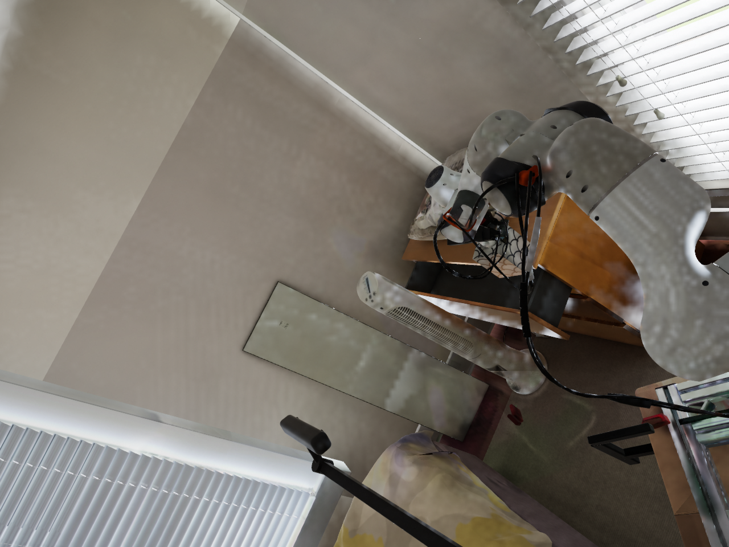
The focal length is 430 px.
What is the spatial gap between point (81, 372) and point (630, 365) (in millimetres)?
2184

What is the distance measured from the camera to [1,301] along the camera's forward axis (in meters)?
1.502

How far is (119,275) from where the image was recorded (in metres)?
1.652

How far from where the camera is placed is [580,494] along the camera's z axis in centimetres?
169.6

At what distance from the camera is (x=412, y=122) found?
1956 millimetres

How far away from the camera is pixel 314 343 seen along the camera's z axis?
2.001 metres

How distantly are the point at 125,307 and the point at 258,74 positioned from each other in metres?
1.089

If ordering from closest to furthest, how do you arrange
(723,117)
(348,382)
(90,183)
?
(723,117)
(90,183)
(348,382)

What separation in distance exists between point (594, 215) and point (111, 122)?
5.456ft

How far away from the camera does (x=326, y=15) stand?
4.828 feet

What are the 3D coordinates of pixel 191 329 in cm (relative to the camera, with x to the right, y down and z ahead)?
(-72.8, 23.3, 179.6)

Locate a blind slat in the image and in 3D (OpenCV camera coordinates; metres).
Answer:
(658, 57), at (0.658, -0.483, 0.960)

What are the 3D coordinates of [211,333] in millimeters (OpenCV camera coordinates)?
(-658, 255, 1834)

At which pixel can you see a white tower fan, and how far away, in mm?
[492,358], 2005 mm

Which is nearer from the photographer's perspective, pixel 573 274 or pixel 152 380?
pixel 573 274

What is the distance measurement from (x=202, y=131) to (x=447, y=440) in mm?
2005

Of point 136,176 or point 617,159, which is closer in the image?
point 617,159

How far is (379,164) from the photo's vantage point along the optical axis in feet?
6.830

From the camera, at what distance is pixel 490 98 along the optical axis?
4.981ft

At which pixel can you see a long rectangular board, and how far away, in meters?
(441, 399), 2.256 meters
